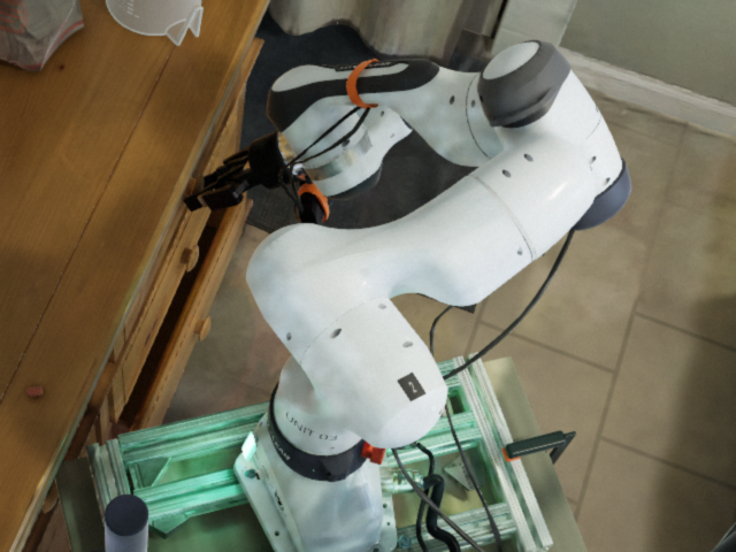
> What depth does the camera see the spot at pixel <636, 373> at, in m?
2.72 m
> How far into the scene is the spot at pixel <695, 159>, counting from the camera, in m?
2.99 m
> If I'm looking through this camera, how far away is the spot at pixel <537, 163>, in m?
1.36 m
> From the spot at pixel <529, 136>, how far is the spot at pixel <636, 373>, in m?
1.41 m
> Is it the case that the spot at pixel <211, 511> is closer to the camera than the spot at pixel <396, 207>?
yes
> Tell me how far into the scene the spot at pixel <6, 200> sits, measured from the camera. Report lengths in m.
1.72 m
> What's the distance to the spot at pixel <529, 136> from the camera position, in m?
1.40 m
